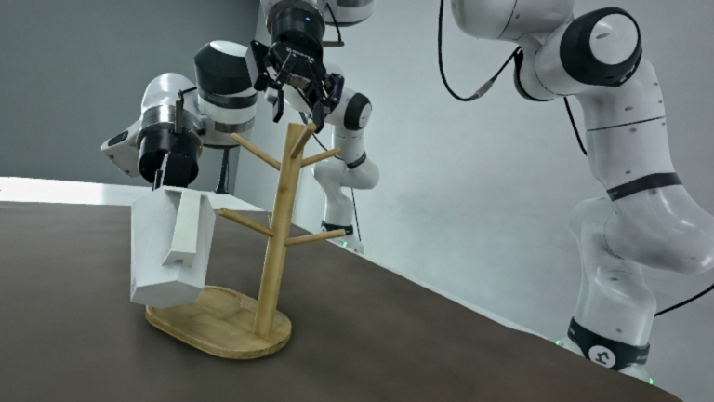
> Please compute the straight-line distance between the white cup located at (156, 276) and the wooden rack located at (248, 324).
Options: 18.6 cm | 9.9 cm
18.6 cm
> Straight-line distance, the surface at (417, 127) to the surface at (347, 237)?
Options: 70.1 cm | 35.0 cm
70.1 cm
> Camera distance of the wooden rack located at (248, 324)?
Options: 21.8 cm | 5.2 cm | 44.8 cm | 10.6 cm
44.8 cm
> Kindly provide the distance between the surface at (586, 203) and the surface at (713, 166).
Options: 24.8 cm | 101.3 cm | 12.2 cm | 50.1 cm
50.1 cm
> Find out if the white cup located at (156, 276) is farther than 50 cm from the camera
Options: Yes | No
No
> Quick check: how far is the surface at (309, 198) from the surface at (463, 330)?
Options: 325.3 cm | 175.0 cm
175.0 cm
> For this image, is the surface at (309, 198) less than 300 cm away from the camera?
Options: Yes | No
Yes
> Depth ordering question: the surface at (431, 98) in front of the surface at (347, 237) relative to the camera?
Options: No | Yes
No
